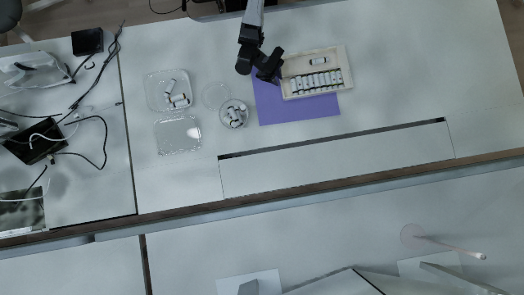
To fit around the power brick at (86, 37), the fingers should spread 0.4 ft.
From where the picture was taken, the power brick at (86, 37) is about 4.6 ft away.
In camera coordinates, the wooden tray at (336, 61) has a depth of 4.6 ft.
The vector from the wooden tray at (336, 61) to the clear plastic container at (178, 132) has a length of 2.3 ft.
